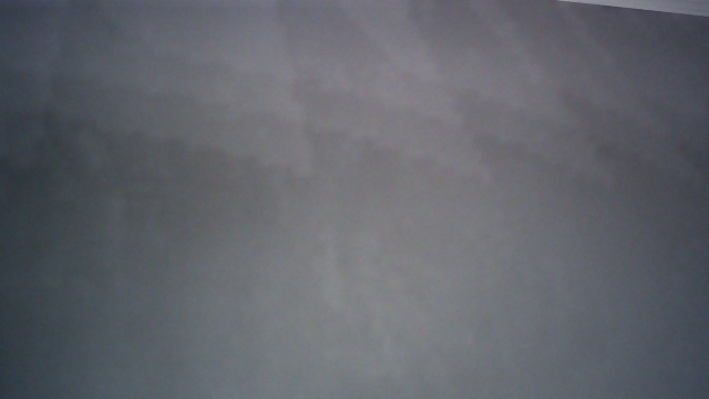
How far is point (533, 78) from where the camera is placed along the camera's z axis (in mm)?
1095

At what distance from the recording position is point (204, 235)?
2.666 feet

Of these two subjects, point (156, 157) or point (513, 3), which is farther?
point (513, 3)

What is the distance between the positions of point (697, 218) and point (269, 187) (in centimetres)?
63.9

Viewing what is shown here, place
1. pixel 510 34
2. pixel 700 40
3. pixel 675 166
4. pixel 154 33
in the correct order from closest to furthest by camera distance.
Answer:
pixel 154 33, pixel 675 166, pixel 510 34, pixel 700 40

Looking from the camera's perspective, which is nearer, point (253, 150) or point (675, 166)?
point (253, 150)

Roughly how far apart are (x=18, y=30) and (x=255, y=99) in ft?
1.13

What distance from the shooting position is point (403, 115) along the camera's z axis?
99.0 centimetres

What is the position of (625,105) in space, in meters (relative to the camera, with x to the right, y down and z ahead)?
(0.451, -0.156, 1.104)

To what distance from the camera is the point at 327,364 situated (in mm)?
754

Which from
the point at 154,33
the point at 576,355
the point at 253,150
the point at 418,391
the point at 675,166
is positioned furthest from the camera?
the point at 675,166

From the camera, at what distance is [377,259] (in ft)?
2.77

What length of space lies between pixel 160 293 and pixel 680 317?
2.213 ft

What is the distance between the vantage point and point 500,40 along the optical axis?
1.13 m

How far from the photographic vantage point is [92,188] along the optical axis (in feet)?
2.68

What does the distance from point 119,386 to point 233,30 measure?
0.56 metres

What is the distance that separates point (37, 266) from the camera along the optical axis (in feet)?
2.46

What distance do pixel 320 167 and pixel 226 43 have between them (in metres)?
0.26

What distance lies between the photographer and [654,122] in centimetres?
109.5

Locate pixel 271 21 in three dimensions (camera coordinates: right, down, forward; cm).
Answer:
(-13.0, -28.0, 104.4)

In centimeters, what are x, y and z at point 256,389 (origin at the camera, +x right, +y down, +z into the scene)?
(-10.7, 20.7, 72.2)

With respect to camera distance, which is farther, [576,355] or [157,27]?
[157,27]

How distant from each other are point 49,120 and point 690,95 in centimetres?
102.6
